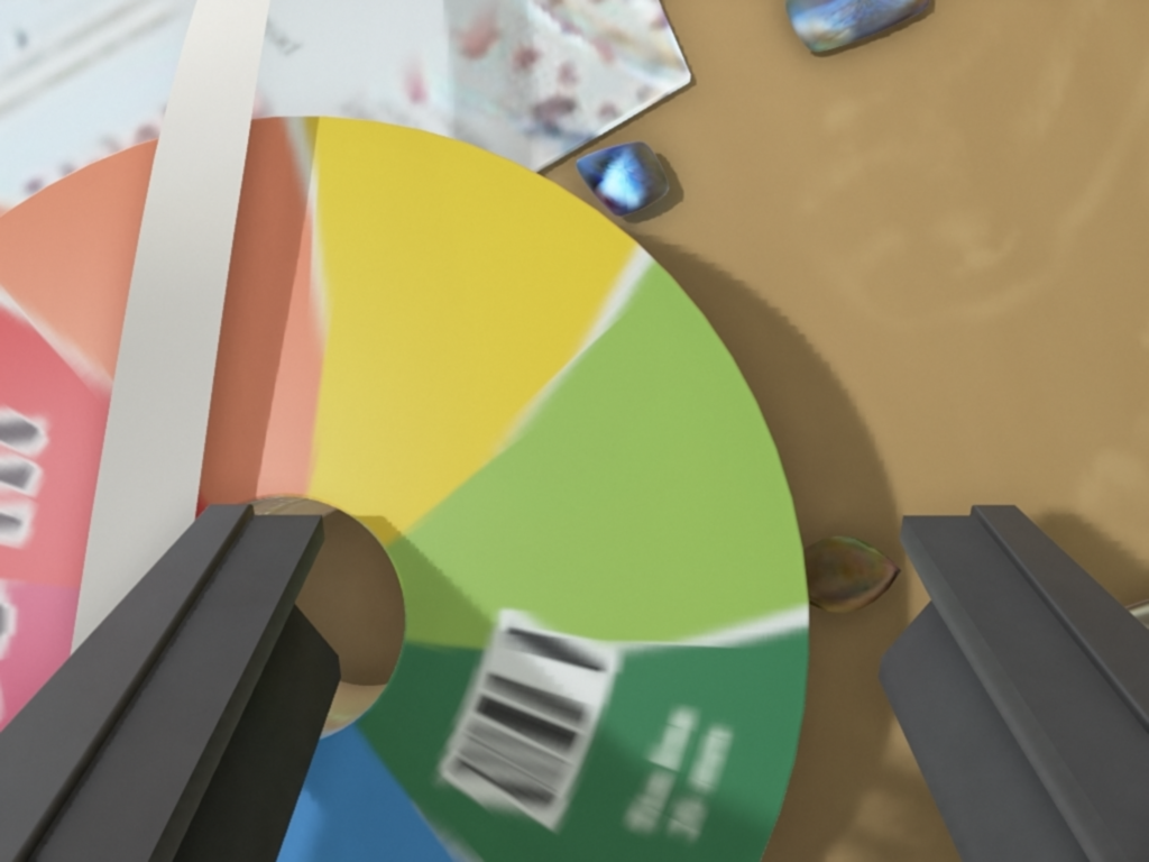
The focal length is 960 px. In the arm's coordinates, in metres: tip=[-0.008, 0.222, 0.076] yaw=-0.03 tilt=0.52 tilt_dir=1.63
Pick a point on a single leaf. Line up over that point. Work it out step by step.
Single leaf: at (832, 578)
Going straight down, the gripper lands at: (613, 562)
Offset right in the picture ≈ 0.033 m
Offset up in the picture ≈ -0.002 m
Picture right, in the arm's axes = (cos(yaw), sin(yaw)) = (cos(-0.03), sin(-0.03)) = (1.000, -0.030)
Picture up, in the arm's axes = (-sin(yaw), cos(yaw)) = (0.030, 1.000)
Move = offset right × picture right + offset up × picture up = 0.033 × (1.000, -0.030) + (-0.002) × (0.030, 1.000) = (0.033, -0.003) m
New position = tip + move = (-0.008, 0.222) + (0.033, -0.003) = (0.025, 0.219) m
Length of the move = √(0.033² + (-0.003)²) = 0.033 m
Lined up to begin with (within 0.02 m)? 0.033 ≥ 0.02, so no
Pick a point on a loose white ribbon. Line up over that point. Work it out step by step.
Loose white ribbon: at (200, 117)
Going straight down, the gripper lands at: (613, 562)
Offset right in the picture ≈ -0.045 m
Offset up in the picture ≈ 0.052 m
Picture right, in the arm's axes = (cos(yaw), sin(yaw)) = (cos(-0.03), sin(-0.03)) = (1.000, -0.030)
Picture up, in the arm's axes = (-sin(yaw), cos(yaw)) = (0.030, 1.000)
Move = offset right × picture right + offset up × picture up = -0.045 × (1.000, -0.030) + 0.052 × (0.030, 1.000) = (-0.043, 0.053) m
New position = tip + move = (-0.008, 0.222) + (-0.043, 0.053) = (-0.051, 0.275) m
Length of the move = √((-0.043)² + 0.053²) = 0.068 m
Lined up to begin with (within 0.02 m)? 0.068 ≥ 0.02, so no
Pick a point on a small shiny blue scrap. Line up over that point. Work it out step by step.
Small shiny blue scrap: at (630, 167)
Going straight down, the gripper lands at: (613, 562)
Offset right in the picture ≈ 0.003 m
Offset up in the picture ≈ 0.060 m
Picture right, in the arm's axes = (cos(yaw), sin(yaw)) = (cos(-0.03), sin(-0.03)) = (1.000, -0.030)
Picture up, in the arm's axes = (-sin(yaw), cos(yaw)) = (0.030, 1.000)
Move = offset right × picture right + offset up × picture up = 0.003 × (1.000, -0.030) + 0.060 × (0.030, 1.000) = (0.005, 0.060) m
New position = tip + move = (-0.008, 0.222) + (0.005, 0.060) = (-0.003, 0.282) m
Length of the move = √(0.005² + 0.060²) = 0.060 m
Lined up to begin with (within 0.02 m)? 0.060 ≥ 0.02, so no
